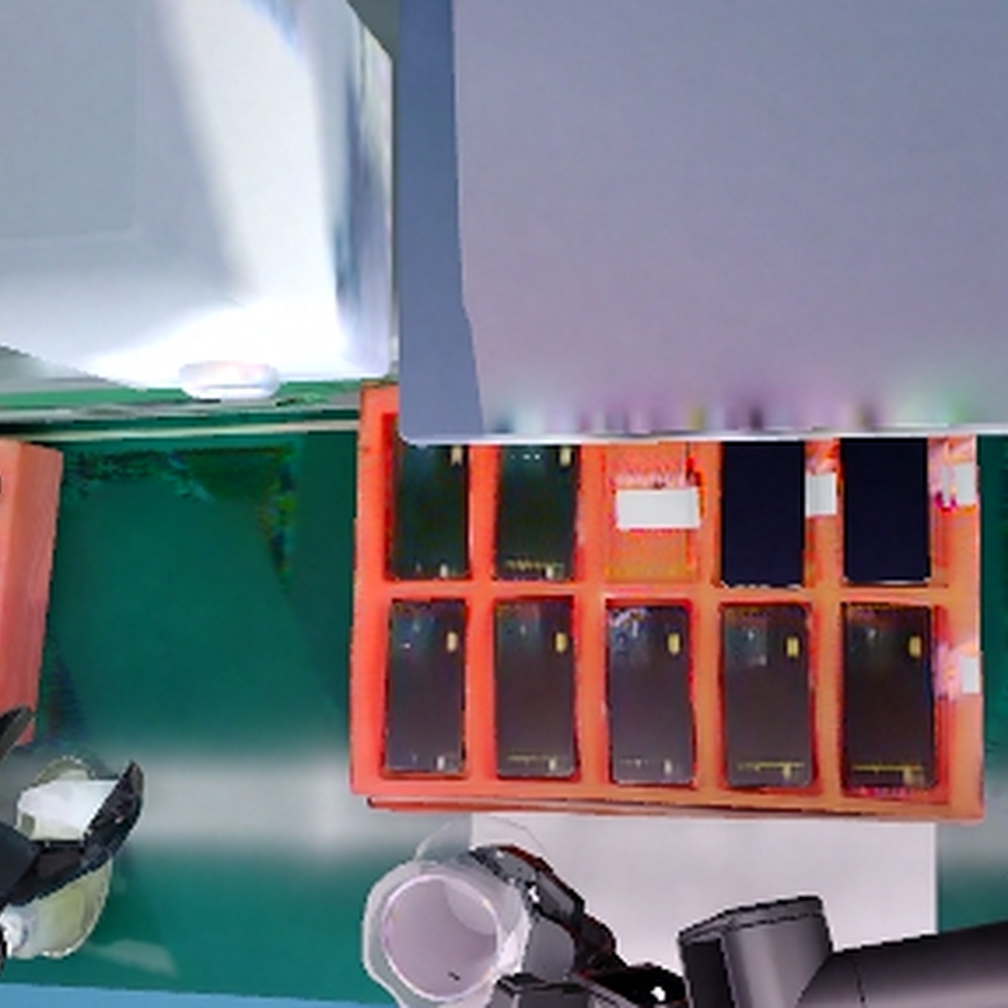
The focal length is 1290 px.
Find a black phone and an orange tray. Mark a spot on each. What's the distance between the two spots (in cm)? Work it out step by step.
Black phone: pixel (880, 495), depth ~ 114.7 cm
Orange tray: pixel (642, 495), depth ~ 119.7 cm
Difference across the image ~ 20.7 cm
Depth difference = 119.7 - 114.7 = 5.0 cm
Distance = sqrt(difference across the image**2 + depth difference**2) = sqrt(20.7**2 + 5.0**2) = 21.3 cm
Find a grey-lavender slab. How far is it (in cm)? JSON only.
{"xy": [439, 313], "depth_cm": 72.1}
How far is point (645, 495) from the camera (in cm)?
119.6
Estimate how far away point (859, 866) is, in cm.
122.2
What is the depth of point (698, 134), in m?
0.695
